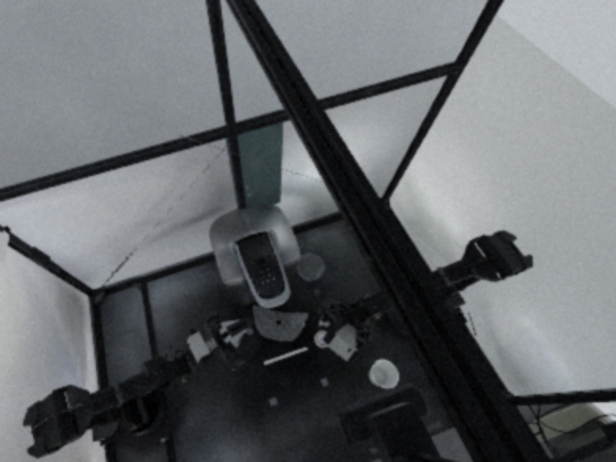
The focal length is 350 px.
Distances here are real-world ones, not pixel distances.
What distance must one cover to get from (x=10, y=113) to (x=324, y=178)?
201.0 centimetres

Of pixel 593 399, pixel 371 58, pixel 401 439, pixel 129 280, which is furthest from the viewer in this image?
pixel 371 58

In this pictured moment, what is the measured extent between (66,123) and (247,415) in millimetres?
1701

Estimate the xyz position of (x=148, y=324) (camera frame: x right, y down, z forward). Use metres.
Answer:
(-0.559, 0.321, 1.135)

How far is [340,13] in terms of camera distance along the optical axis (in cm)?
185.6

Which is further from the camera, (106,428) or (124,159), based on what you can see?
(106,428)

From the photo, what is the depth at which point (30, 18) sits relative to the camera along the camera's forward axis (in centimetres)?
117.6

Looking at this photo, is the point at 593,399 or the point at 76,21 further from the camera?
the point at 76,21

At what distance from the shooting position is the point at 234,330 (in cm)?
95.1

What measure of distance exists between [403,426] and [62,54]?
185.1 centimetres

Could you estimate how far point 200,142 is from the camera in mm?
722

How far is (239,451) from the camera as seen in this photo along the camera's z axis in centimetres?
103.7

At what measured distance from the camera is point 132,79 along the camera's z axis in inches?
63.35

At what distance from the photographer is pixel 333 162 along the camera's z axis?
9.34 inches

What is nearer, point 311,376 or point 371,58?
point 311,376

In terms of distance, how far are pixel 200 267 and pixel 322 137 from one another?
3.662 ft

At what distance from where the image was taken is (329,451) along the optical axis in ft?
3.518

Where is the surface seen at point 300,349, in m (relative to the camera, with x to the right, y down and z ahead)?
(-0.041, 0.383, 1.185)

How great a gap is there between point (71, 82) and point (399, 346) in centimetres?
183.1

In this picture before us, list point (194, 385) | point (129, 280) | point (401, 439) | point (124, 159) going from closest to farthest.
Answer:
point (401, 439)
point (124, 159)
point (194, 385)
point (129, 280)

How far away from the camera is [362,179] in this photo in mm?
233

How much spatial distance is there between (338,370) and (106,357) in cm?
76.9

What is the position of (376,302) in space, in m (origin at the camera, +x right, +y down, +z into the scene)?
(0.150, 0.169, 0.909)
